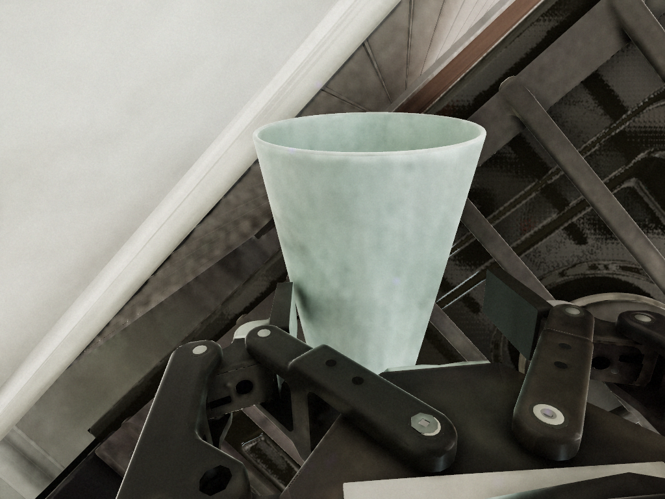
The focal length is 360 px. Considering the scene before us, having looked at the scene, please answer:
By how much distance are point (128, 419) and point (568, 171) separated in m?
0.352

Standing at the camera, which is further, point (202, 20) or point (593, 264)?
point (593, 264)

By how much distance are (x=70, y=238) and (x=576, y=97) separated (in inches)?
10.53

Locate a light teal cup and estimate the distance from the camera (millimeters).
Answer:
[388,267], 129 millimeters

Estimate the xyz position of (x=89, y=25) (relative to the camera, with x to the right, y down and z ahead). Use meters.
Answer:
(-0.057, -0.053, 0.085)

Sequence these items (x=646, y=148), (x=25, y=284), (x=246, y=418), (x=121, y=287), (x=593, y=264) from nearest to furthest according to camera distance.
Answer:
(x=25, y=284)
(x=646, y=148)
(x=593, y=264)
(x=121, y=287)
(x=246, y=418)

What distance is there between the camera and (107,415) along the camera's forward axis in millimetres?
340

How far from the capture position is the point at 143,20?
0.316ft

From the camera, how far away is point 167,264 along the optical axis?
0.402 metres

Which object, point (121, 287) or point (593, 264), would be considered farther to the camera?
point (121, 287)

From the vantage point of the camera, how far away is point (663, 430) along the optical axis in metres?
0.101

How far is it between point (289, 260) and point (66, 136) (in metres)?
0.084

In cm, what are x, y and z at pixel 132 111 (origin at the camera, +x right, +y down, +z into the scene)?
(-6.9, -4.8, 12.5)

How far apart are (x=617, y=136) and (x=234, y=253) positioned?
851mm

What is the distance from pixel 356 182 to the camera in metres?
0.110

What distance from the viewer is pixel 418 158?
10.7 cm

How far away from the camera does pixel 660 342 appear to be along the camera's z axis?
0.102m

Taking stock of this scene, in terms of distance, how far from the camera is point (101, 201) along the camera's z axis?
163 millimetres
